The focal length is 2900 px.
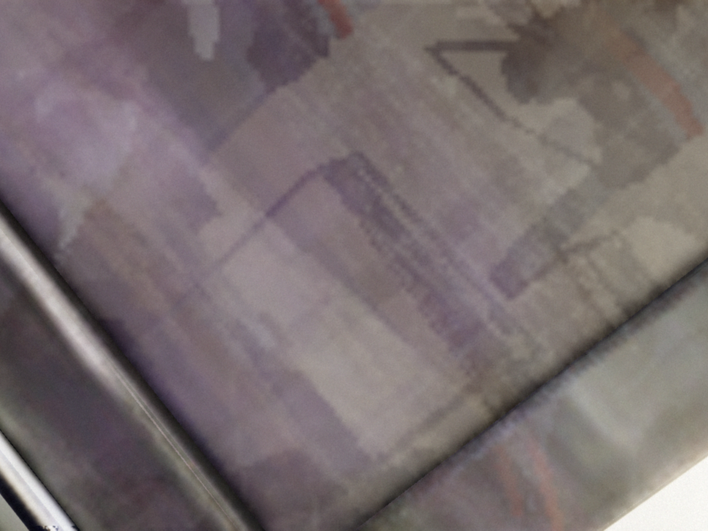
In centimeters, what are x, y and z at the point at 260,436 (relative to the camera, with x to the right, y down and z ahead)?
(-2.7, 5.0, 84.6)

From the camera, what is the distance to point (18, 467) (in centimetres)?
88.0

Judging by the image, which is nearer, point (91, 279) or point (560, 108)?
point (560, 108)

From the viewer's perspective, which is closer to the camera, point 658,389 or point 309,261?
point 658,389

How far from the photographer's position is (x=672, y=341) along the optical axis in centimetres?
76.1

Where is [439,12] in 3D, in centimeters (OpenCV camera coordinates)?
(2.3, -6.7, 77.1)

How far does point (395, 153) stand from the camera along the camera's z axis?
0.792 m

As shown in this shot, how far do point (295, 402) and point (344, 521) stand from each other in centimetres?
3.8

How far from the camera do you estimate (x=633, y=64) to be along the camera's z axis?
749mm

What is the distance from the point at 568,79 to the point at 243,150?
0.105m

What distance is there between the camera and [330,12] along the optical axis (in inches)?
30.97

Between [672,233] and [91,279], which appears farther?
[91,279]

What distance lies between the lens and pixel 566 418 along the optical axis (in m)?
0.785

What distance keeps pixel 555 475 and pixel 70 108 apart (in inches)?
7.00

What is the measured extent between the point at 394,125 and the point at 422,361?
6.9 centimetres

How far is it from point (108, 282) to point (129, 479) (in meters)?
0.060

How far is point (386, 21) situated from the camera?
77.9 cm

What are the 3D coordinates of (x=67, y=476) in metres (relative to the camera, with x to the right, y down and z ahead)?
(-0.087, 0.064, 0.875)

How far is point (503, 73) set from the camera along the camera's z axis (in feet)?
2.519

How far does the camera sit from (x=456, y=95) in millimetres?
777

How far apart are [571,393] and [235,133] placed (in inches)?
4.77
